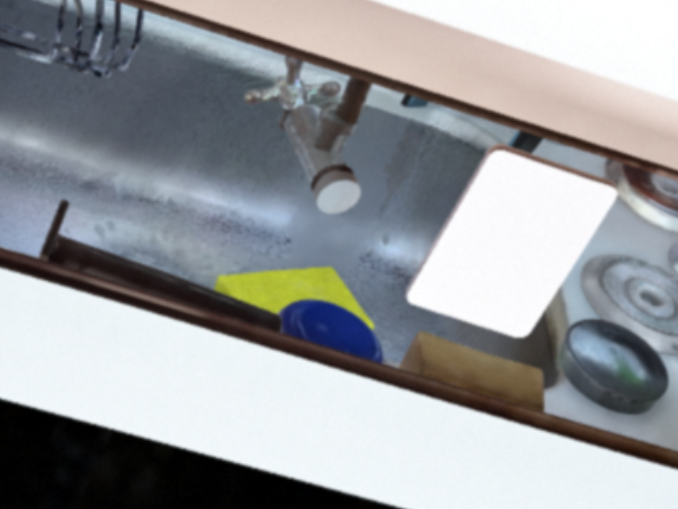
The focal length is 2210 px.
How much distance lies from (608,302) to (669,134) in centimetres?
53.1

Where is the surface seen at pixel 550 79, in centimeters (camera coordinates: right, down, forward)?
(10.9, -9.0, 114.1)

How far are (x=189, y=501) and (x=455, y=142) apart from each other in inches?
21.08

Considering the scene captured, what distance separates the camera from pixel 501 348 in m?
1.730

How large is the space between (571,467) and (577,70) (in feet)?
1.156

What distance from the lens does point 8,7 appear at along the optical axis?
5.649ft

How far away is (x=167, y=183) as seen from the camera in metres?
1.802

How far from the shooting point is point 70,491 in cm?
178.6

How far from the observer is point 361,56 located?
1084mm

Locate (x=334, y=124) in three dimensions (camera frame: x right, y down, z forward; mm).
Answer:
(-2, -75, 1273)

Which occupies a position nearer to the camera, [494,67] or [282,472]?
[494,67]

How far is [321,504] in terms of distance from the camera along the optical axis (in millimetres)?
2171

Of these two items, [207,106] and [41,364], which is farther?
[207,106]

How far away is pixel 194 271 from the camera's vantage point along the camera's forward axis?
1.756m

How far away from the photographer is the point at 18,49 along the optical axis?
63.11 inches

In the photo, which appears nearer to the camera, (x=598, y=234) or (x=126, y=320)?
(x=126, y=320)

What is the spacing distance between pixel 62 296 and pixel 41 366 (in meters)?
0.058
